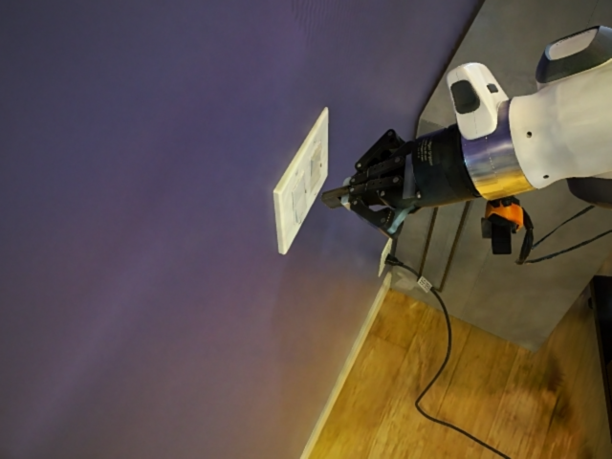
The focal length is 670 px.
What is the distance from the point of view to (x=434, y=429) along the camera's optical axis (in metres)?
1.762

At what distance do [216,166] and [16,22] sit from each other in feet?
0.833

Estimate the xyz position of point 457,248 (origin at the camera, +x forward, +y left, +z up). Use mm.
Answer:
(1634, -367, -45)

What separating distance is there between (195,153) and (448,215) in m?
1.136

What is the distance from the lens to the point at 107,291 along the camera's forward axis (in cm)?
44.0

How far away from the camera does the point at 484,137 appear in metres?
0.605

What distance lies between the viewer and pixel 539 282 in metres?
1.582

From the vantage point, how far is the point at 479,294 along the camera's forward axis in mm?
1756

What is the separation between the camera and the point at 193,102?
453 mm

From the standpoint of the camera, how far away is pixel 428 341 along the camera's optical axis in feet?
6.190

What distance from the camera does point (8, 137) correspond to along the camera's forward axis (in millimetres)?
302

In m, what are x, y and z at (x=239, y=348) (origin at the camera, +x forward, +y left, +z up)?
(0.782, 0.077, -0.138)

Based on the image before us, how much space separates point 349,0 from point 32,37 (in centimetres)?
44.4

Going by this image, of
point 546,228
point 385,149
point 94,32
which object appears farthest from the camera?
point 546,228

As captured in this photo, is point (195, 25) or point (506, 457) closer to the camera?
point (195, 25)

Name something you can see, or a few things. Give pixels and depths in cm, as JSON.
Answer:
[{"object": "white light switch", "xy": [299, 163], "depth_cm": 70.7}, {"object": "light switch paddle", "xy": [298, 206], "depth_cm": 75.4}]

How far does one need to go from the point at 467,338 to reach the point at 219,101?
1544 millimetres

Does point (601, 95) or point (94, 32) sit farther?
point (601, 95)
